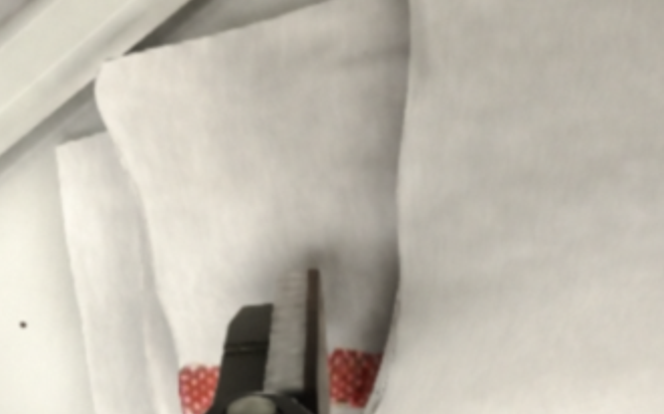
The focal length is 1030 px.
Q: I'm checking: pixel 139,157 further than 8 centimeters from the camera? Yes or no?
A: Yes
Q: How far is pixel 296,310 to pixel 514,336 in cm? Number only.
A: 3.5
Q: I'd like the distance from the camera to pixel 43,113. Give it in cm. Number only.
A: 17.8
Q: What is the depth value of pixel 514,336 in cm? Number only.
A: 15.5
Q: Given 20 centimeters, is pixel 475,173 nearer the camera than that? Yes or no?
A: Yes
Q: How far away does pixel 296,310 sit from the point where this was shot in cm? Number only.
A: 14.4
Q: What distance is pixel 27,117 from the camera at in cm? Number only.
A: 17.2
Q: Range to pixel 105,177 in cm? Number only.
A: 19.2
